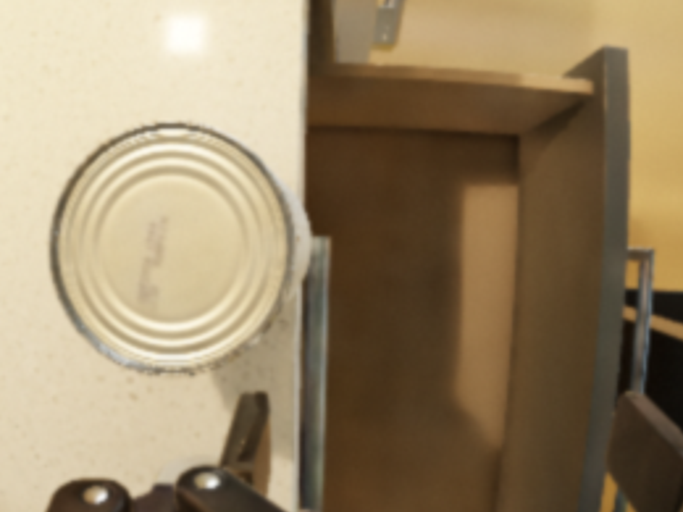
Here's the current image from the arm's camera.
- Tell me the distance from the viewpoint to the food can seen at (161,292). Answer in inches. A rough figure will do. Write numbers in words.
- eight inches
- Please report the distance between the lens and the point at (195,11). Answer in inches. A rough figure will do. Write numbers in words.
- twelve inches
- Depth of the point at (403,35) from the viewer? Answer in inches. A rough figure will do. Write numbers in words.
- forty-seven inches
- Assess if the point at (206,300) is at a larger distance from the camera than the point at (510,177).
- no
